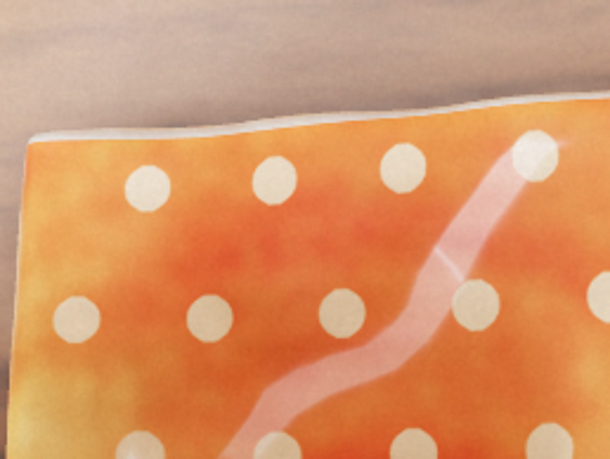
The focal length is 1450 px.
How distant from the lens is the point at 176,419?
0.094 m

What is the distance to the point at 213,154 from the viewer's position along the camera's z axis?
0.096 meters

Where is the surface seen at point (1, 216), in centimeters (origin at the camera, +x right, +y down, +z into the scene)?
(-2.5, -0.1, 12.2)

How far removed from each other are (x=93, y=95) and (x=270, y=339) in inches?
1.45

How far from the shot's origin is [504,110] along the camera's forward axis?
9.4 centimetres

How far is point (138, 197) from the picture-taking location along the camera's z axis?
0.314ft

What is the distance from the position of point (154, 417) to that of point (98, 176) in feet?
0.053

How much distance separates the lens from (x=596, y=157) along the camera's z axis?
94 mm

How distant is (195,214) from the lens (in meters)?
0.095

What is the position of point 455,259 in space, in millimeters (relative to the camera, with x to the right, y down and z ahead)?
(10, 2, 93)

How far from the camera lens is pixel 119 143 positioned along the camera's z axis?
0.096 m

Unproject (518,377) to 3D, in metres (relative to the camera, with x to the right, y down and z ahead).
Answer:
(0.014, 0.009, 0.093)

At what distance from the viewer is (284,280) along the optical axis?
0.094 metres

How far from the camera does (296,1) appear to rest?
0.400 feet
